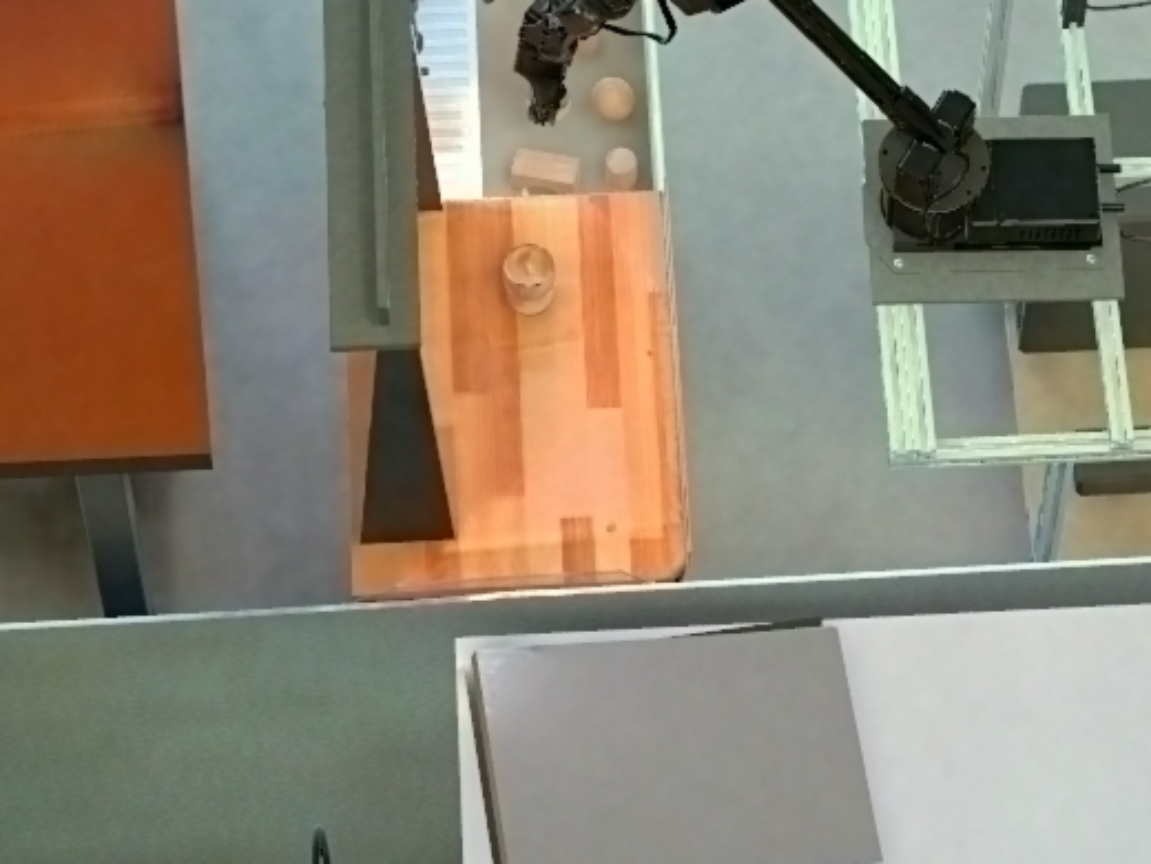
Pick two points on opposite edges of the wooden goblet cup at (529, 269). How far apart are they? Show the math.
True size ≈ 6.9 cm
Edge pixels: (529, 243), (529, 316)
Size in the image = 316 − 243 = 73 px
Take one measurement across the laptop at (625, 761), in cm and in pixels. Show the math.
True size ≈ 31.0 cm
Edge pixels: (480, 776), (858, 737)
Size in the image = √((858 − 480)² + (776 − 737)²) = 380 px
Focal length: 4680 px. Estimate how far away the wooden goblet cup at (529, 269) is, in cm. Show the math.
Depth = focal length × true size ÷ size in the image = 4680 × 6.9 ÷ 73 = 442.4 cm
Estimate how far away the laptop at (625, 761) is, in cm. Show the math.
Depth = focal length × true size ÷ size in the image = 4680 × 31.0 ÷ 380 = 381.8 cm
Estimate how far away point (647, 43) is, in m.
4.413
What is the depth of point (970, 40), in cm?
504.8
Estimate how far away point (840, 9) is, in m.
5.066
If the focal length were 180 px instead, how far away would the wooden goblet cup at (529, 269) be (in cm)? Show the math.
Depth = focal length × true size ÷ size in the image = 180 × 6.9 ÷ 73 = 17.0 cm
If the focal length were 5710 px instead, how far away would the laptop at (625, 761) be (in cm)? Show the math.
Depth = focal length × true size ÷ size in the image = 5710 × 31.0 ÷ 380 = 465.8 cm
